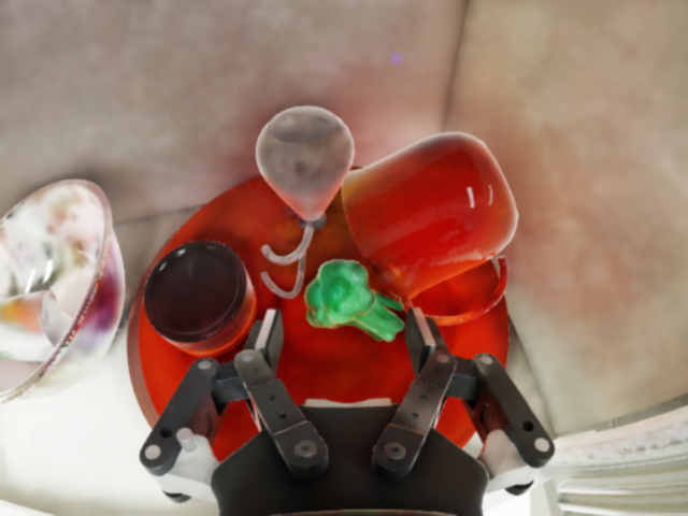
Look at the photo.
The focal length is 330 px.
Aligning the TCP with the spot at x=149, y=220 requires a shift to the left.
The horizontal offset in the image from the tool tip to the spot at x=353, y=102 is 0.7 centimetres to the right.
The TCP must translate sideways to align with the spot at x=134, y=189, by 18.1 centimetres to the left.
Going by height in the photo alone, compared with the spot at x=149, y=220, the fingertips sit lower.
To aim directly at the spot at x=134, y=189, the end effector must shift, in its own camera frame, up.
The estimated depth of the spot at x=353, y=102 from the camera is 23.4 centimetres.
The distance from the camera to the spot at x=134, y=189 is 24.5 centimetres.
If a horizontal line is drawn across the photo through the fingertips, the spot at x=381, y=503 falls below it.
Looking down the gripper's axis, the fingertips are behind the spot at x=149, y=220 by 10.7 centimetres.
